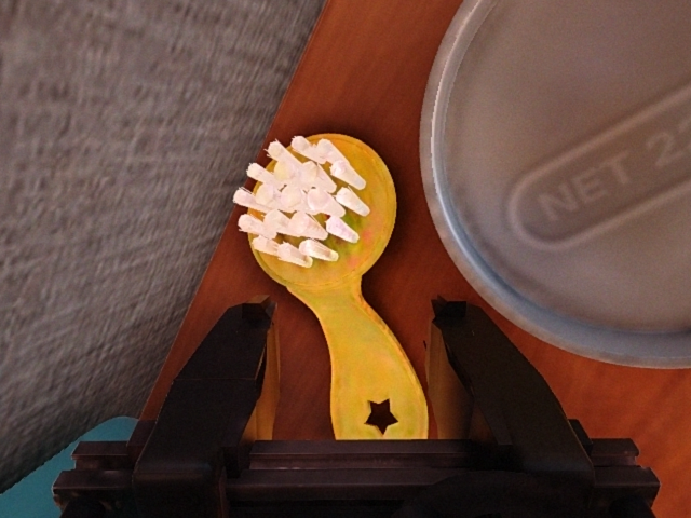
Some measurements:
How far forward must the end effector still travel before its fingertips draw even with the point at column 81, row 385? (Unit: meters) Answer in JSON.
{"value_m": 0.009}
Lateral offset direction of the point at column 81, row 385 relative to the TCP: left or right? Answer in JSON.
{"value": "left"}
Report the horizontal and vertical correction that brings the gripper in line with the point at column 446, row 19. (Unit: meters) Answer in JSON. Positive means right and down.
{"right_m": 0.022, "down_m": -0.071}
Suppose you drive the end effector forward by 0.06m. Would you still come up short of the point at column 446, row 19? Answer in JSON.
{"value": false}
